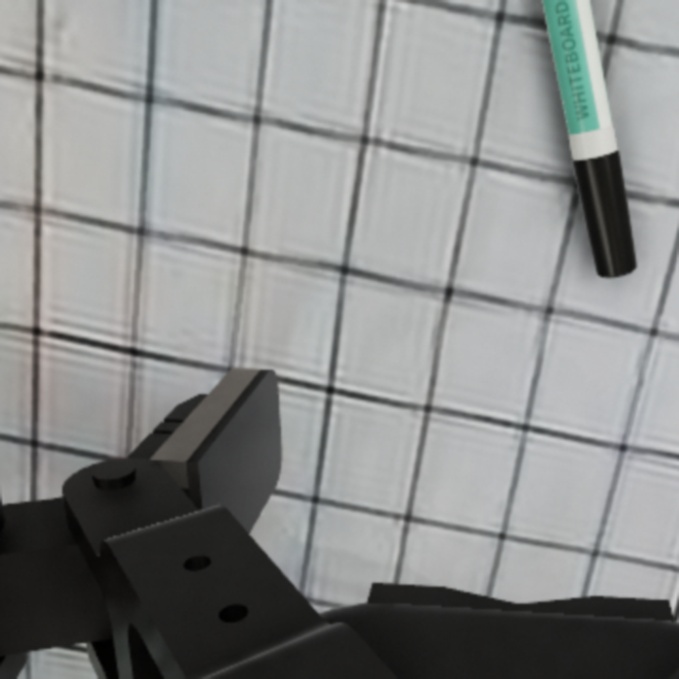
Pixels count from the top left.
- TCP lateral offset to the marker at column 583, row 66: right: 0.018 m
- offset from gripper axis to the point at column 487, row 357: left: 0.012 m; down: 0.046 m
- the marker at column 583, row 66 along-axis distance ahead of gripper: 0.139 m
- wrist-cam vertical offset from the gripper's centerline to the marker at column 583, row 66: up: 0.057 m
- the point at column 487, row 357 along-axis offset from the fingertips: 0.152 m
